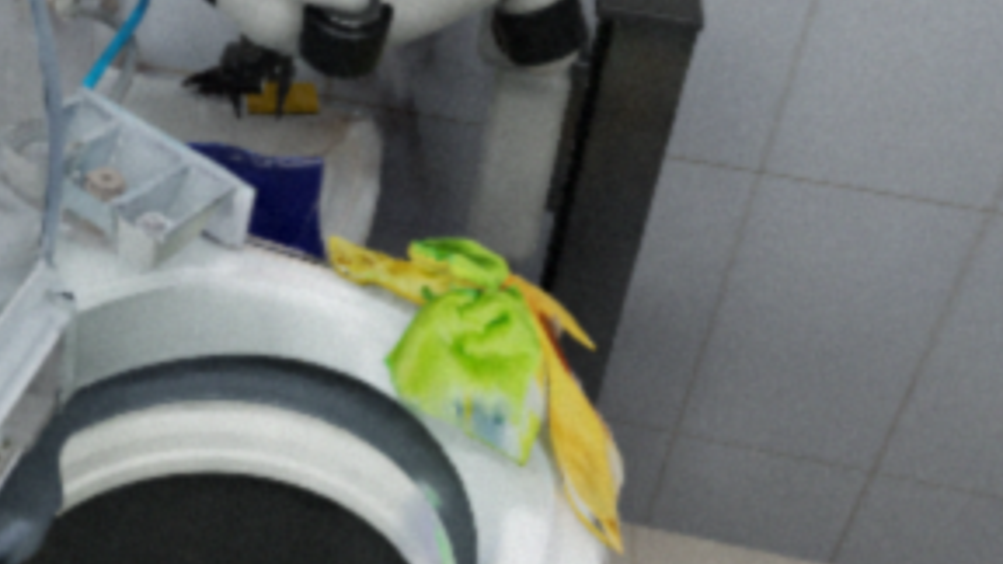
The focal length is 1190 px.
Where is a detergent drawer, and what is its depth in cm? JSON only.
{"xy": [165, 179], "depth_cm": 123.5}
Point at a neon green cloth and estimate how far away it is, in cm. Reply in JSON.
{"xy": [471, 335], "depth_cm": 118.4}
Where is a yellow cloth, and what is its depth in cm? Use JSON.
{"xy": [350, 266], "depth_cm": 129.2}
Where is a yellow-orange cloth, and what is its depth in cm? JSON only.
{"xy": [583, 426], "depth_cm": 117.6}
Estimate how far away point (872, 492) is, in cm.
221.9
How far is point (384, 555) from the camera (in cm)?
138.1
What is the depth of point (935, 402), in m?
2.09
